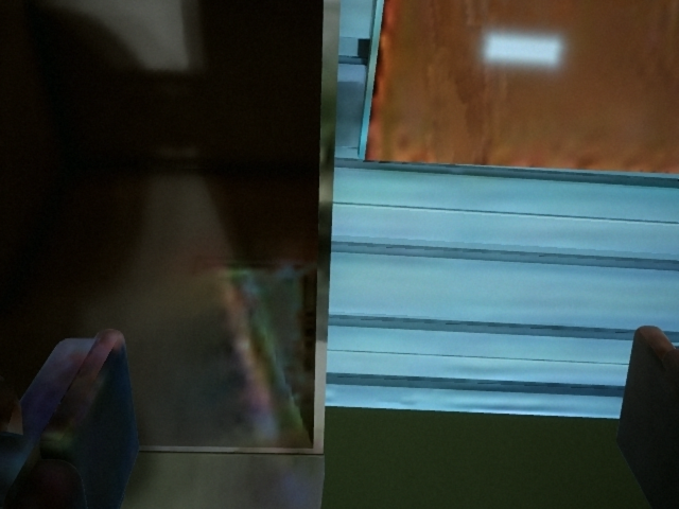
Depth to the spot at (216,106), please. Use millimetres. Answer: 262 millimeters
whats closer to the camera the spot at (239,333) or the spot at (560,360) Answer: The spot at (239,333)
Looking at this photo, what's the depth of the spot at (350,461)? Use millimetres. Answer: 1339 millimeters
How far does the spot at (511,177) lie from the point of view of this shot? Use millimetres. Answer: 290 millimeters
Depth order question: does the spot at (569,446) come after the spot at (41,374) going away from the camera? Write 1 for yes and 0 for no. Answer: 1
